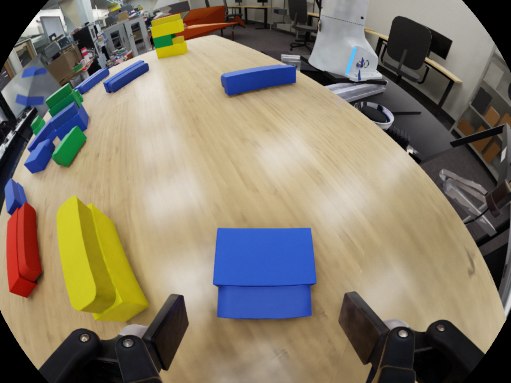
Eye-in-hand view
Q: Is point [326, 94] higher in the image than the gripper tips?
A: Yes.
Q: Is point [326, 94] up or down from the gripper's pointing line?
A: In the gripper's frame, pointing straight at point [326, 94] requires the gripper to move up.
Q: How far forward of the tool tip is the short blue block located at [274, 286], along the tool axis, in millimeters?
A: Around 5 mm forward.
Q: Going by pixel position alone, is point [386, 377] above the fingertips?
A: No.
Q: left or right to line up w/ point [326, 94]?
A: Should be right.
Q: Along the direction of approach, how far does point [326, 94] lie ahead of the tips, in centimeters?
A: 20.4 cm or so.
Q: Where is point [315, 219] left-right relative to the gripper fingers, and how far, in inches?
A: 1.9 in to the right to line up with point [315, 219].
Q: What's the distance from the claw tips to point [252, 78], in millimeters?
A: My estimate: 297 mm.
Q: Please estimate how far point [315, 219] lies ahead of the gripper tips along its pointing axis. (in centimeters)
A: About 6.5 cm along the axis.
